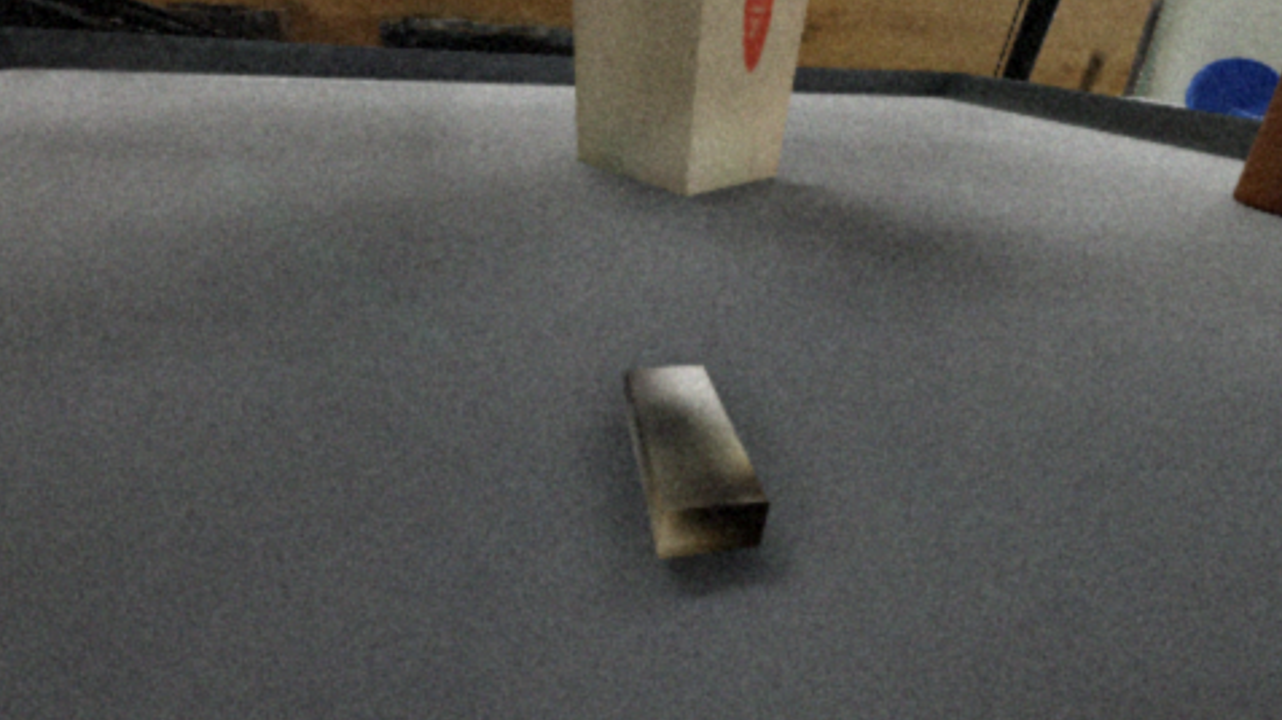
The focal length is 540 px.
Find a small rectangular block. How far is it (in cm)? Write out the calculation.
Position in the image: (700, 501)
Opposite edges: (640, 469), (741, 447)
Size in the image = sqrt((741 - 640)^2 + (469 - 447)^2) = 103 px
Physical size: about 1.4 cm
Depth = focal length * physical size / size in the image = 540 * 1.4 / 103 = 7.3 cm
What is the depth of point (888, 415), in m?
0.10
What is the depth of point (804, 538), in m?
0.07
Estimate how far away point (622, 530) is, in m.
0.07
